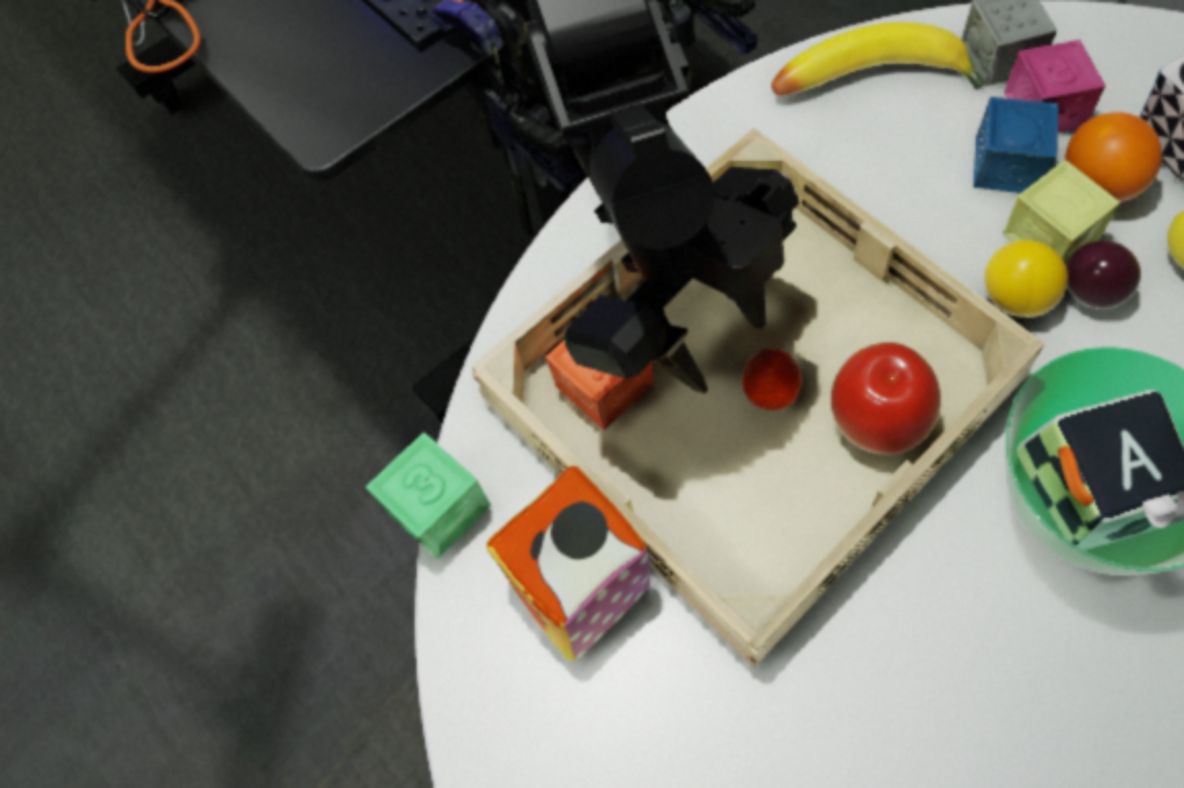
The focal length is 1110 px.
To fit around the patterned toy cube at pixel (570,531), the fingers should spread 8.2 centimeters.
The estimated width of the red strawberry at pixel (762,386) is 4.3 centimeters.
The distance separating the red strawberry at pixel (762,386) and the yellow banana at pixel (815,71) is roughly 31.2 centimeters.
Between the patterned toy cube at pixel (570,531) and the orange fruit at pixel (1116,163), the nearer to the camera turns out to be the patterned toy cube.
